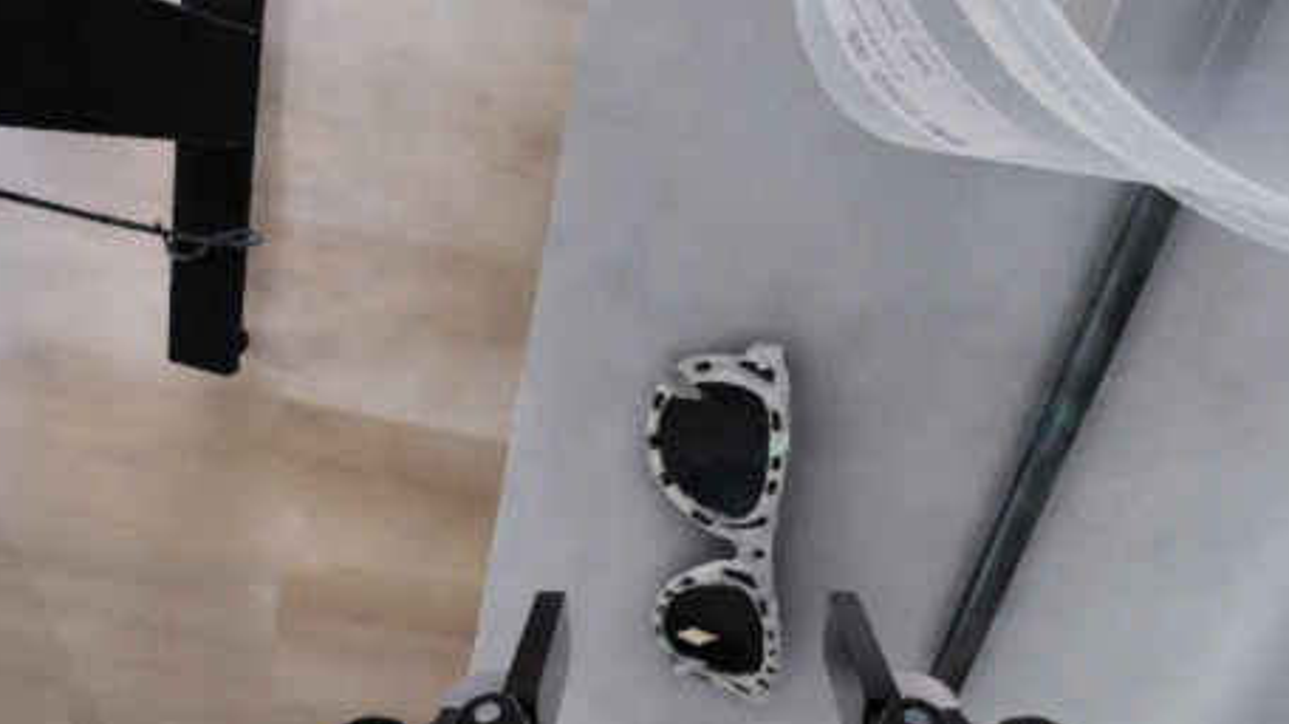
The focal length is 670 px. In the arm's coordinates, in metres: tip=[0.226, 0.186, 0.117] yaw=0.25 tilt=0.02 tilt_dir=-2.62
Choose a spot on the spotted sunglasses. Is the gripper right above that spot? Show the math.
Spotted sunglasses: at (705, 439)
Going straight down, the gripper lands at: (694, 524)
Offset right in the image ≈ 0.003 m
Offset up in the image ≈ 0.034 m
Image right, in the arm's axes = (cos(yaw), sin(yaw)) = (cos(0.25), sin(0.25)) = (0.969, 0.247)
Image up, in the arm's axes = (-sin(yaw), cos(yaw)) = (-0.247, 0.969)
Move = offset right * image right + offset up * image up = 0.003 * (0.969, 0.247) + 0.034 * (-0.247, 0.969) = (-0.005, 0.034) m
New position = tip + move = (0.226, 0.186) + (-0.005, 0.034) = (0.221, 0.220) m
Distance to move = sqrt((-0.005)^2 + 0.034^2) = 0.034 m
Lined up (within 0.02 m)? 0.034 >= 0.02, so no
